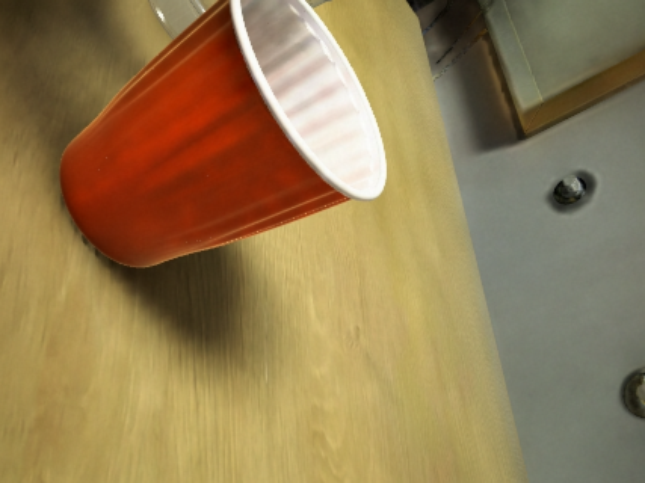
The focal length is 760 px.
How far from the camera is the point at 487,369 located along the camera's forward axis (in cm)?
69.3

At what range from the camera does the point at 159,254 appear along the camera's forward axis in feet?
1.035

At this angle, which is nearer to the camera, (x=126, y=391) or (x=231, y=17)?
(x=231, y=17)

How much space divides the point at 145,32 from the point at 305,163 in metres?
0.207

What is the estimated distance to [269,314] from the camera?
41.1cm

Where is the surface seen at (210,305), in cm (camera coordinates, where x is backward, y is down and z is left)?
(-36.8, 3.1, 5.4)

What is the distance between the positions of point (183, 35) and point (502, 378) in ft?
1.744

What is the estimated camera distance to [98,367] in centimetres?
29.0

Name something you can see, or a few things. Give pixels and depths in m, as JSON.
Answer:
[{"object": "orange cup", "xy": [239, 154], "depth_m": 0.266}]

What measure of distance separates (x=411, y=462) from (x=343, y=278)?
12.6 centimetres

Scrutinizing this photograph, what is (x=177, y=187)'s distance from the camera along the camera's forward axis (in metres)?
0.281

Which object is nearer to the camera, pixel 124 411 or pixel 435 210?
pixel 124 411

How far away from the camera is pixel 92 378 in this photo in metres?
0.285

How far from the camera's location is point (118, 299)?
1.033 feet

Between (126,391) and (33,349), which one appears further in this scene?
(126,391)

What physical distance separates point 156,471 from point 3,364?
7.3cm

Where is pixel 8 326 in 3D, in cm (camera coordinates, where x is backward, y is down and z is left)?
(-26.2, 2.9, 10.7)

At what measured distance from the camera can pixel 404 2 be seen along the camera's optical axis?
1.079 metres
